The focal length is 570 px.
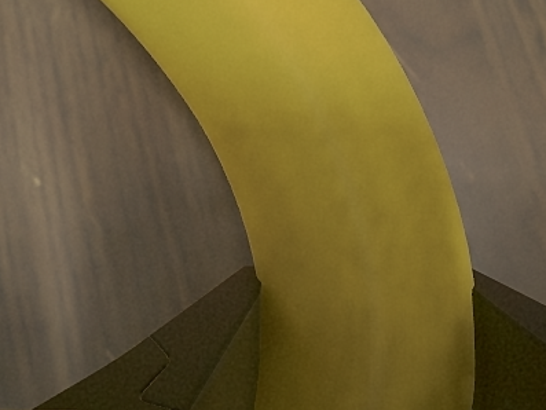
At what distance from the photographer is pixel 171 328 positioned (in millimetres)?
78

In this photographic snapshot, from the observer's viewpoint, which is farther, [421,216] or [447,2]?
[447,2]

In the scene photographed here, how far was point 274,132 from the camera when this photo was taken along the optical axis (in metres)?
0.089

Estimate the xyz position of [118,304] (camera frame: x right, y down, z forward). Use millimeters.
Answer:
(-39, 25, 150)

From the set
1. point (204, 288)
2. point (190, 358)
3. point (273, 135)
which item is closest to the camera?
point (190, 358)

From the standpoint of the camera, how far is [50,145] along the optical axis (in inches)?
6.09

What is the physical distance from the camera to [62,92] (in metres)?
0.156

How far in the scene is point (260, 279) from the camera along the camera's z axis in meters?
0.097

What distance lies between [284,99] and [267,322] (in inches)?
1.45

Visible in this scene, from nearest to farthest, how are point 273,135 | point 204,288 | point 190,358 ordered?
point 190,358, point 273,135, point 204,288

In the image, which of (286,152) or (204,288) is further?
(204,288)

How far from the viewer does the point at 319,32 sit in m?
0.089

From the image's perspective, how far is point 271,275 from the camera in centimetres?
9.4

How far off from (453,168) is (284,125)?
7.5 centimetres

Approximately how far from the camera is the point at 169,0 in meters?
0.094

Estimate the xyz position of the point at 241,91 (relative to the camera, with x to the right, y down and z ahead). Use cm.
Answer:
(-0.5, -1.8, 9.1)

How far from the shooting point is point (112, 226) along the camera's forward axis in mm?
152

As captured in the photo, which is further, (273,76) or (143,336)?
(143,336)

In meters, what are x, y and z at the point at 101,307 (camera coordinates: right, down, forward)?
(-0.044, 0.026, 0.151)

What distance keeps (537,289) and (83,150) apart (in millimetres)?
124

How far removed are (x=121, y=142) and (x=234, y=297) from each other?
0.080m

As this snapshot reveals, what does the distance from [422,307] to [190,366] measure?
0.037 meters

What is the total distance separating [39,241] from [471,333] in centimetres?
11.2
